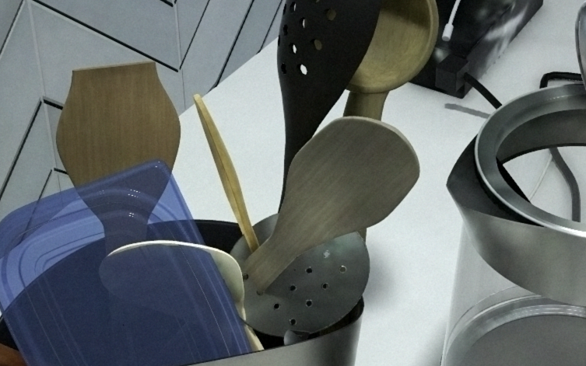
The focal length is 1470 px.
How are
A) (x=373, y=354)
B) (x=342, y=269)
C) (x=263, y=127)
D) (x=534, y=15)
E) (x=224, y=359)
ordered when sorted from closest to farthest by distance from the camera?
(x=224, y=359) → (x=342, y=269) → (x=373, y=354) → (x=263, y=127) → (x=534, y=15)

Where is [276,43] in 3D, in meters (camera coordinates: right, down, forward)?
(-0.014, -0.122, 1.277)

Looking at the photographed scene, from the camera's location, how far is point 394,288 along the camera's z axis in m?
1.033

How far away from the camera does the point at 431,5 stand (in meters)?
0.774

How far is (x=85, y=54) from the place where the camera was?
1065 millimetres

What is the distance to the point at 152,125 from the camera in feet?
2.557

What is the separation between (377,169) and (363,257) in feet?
0.347

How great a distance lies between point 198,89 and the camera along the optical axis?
1.208m

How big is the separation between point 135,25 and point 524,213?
460 mm

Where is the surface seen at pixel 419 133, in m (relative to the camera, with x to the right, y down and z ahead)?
(0.101, -0.040, 1.173)

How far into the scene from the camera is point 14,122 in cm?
102.4

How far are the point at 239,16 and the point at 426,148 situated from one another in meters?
0.197

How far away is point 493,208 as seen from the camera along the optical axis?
2.436ft

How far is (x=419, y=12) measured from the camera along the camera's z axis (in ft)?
2.610

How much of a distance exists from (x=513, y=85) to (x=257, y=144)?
22.5 cm

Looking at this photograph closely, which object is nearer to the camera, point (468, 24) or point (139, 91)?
point (139, 91)

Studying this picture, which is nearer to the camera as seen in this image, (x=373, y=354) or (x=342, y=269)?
(x=342, y=269)
